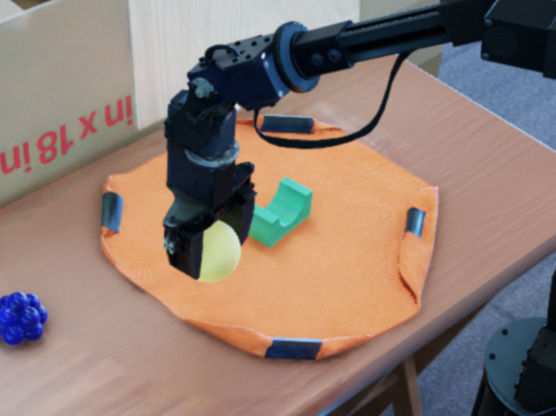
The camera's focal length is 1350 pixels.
For this photo, is the point at 445,368 or the point at 107,211 closer to the camera? Tell me briefly. The point at 107,211 is the nearer one.
what depth is the point at 385,46 at
Tell me briefly. Somewhere near 86.4 cm.
In the actual world, the point at 385,46 is how far from the point at 302,57? Tell me briefly. ~6.2 cm
What distance separates the point at 2,25 from the camera? Tell me briefly. Somewhere near 112.4 cm.
Could you tell me how far apart the point at 60,173 and the point at 2,25 really are? Tell me briefly. Around 16.9 cm, point to point.
distance from camera to the point at 535,100? Tell me briefly. It's roughly 263.0 cm from the lens.
what is distance of the point at 60,173 to the camera
Tell me briefly. I'd say 123.9 cm.
So how far away from us is the point at 302,57 in this picture? Tell me briefly. About 89.7 cm from the camera.
